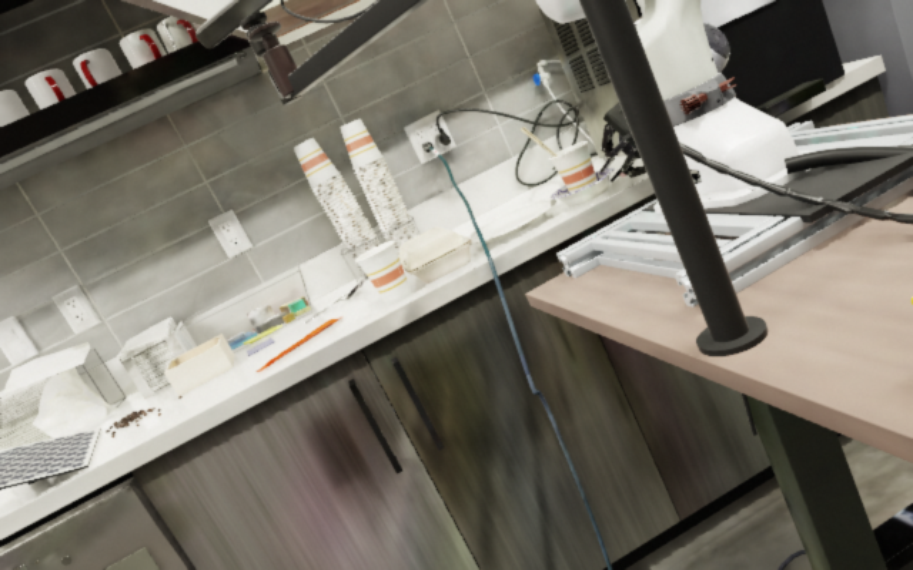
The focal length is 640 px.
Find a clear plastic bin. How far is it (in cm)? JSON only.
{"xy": [240, 311], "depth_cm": 159.5}
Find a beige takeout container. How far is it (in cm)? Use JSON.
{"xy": [454, 252], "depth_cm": 131.9}
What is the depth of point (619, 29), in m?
0.493
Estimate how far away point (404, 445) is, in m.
1.334
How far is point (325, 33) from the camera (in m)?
1.739
